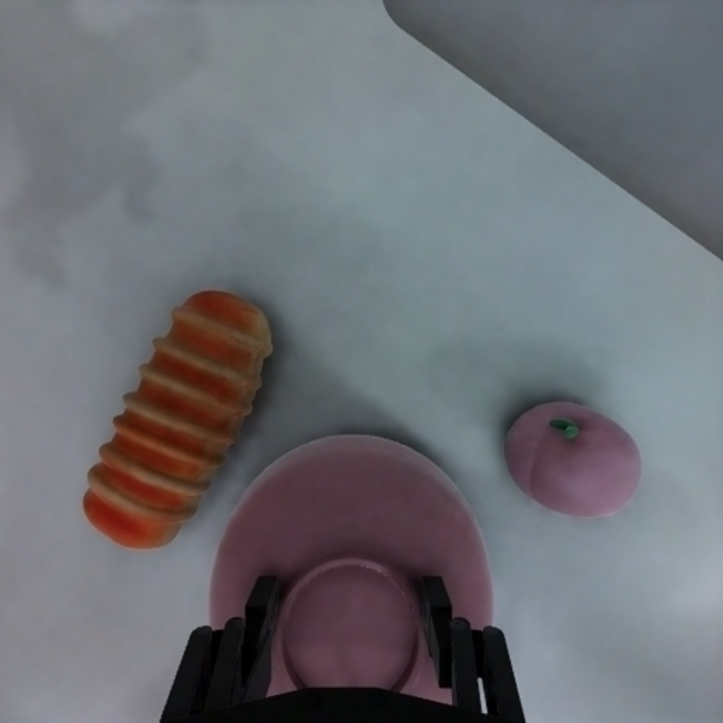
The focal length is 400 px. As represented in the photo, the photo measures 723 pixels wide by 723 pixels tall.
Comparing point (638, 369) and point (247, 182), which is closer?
point (638, 369)

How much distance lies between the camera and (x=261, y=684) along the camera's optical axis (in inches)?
4.68

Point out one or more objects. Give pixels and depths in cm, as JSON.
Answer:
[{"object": "orange brown striped bread", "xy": [209, 404], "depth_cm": 21.1}, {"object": "pink toy peach", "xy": [558, 461], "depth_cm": 20.4}]

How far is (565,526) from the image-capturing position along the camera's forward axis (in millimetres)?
240

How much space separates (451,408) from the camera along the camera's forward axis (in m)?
0.251

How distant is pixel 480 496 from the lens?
24.3 centimetres

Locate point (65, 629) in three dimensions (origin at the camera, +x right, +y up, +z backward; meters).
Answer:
(-0.170, -0.154, -0.230)

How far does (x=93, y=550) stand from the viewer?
0.237 metres

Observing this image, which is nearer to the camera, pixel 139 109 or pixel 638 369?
pixel 638 369

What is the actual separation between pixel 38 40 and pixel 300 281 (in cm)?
27.2

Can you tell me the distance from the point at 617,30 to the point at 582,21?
0.021 metres

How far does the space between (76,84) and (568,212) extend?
361 mm

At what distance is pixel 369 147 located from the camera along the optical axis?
0.281 metres

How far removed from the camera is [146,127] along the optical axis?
28.4cm

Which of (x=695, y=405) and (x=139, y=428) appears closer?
(x=139, y=428)

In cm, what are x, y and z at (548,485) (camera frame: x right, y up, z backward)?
(9.7, -6.4, -20.7)

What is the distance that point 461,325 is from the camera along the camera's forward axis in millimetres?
260

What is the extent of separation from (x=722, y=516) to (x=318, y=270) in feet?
0.954
